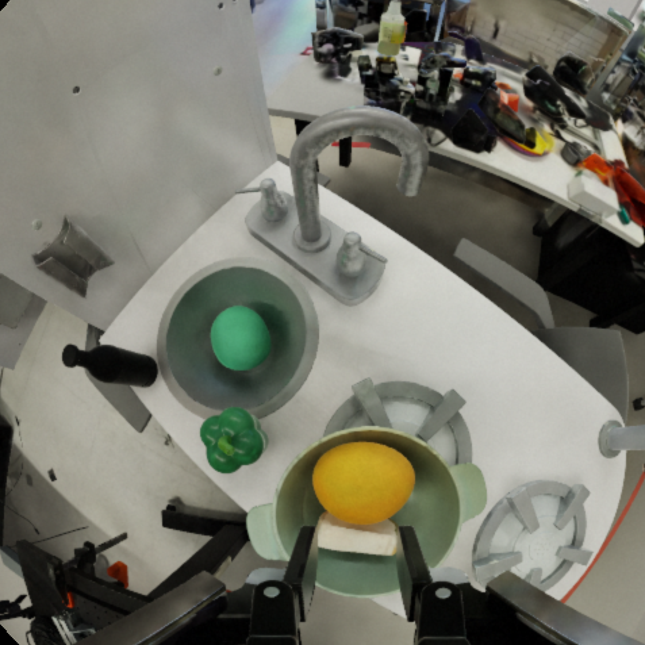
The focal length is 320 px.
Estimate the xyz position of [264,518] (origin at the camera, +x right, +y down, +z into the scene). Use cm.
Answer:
(-3.9, 12.2, 17.6)

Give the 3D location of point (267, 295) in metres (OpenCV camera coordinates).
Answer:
(-0.060, -0.029, 0.349)

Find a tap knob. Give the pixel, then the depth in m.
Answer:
(269, 198), 0.284 m

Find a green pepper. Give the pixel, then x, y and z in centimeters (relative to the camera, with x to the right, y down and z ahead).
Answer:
[221,436], at (-7.4, 8.1, 21.6)

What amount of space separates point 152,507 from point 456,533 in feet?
4.34

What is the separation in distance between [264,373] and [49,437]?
62.80 inches

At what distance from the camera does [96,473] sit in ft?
3.55

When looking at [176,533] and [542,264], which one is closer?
[176,533]

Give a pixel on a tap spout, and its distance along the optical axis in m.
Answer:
(356, 125), 0.169 m

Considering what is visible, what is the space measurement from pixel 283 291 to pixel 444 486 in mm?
234

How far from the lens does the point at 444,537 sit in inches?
6.80

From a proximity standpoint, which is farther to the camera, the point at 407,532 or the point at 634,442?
the point at 634,442

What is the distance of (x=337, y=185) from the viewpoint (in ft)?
4.59

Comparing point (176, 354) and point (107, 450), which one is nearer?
point (176, 354)

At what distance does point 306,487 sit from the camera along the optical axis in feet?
0.71

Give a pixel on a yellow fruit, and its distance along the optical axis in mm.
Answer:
[353, 486], 164 mm

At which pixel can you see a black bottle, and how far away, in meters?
(138,369), 0.255 meters

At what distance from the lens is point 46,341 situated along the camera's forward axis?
50.13 inches

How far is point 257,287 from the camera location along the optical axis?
0.34 meters

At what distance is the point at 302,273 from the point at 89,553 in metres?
0.65

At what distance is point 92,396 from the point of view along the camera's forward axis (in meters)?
1.18

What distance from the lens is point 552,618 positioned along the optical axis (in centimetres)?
4.0
